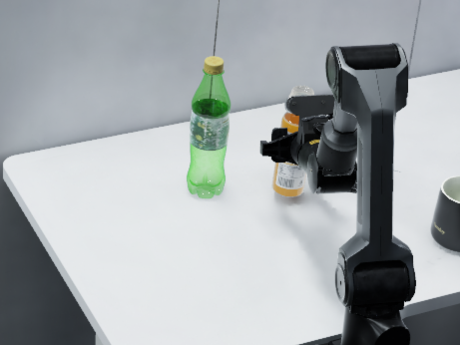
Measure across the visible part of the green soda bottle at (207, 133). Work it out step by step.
Actual size: about 6.2 cm
Opposite edges: (189, 132), (228, 135)
Size in pixels = sqrt((228 - 189)^2 + (135 - 132)^2) = 39 px
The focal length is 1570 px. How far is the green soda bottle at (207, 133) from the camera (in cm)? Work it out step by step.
Depth = focal length * actual size / size in pixels = 1570 * 6.2 / 39 = 249.6 cm
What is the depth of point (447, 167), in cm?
264.6
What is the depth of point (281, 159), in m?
2.410
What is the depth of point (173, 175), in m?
2.593
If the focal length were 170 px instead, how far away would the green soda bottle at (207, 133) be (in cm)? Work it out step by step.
Depth = focal length * actual size / size in pixels = 170 * 6.2 / 39 = 27.0 cm
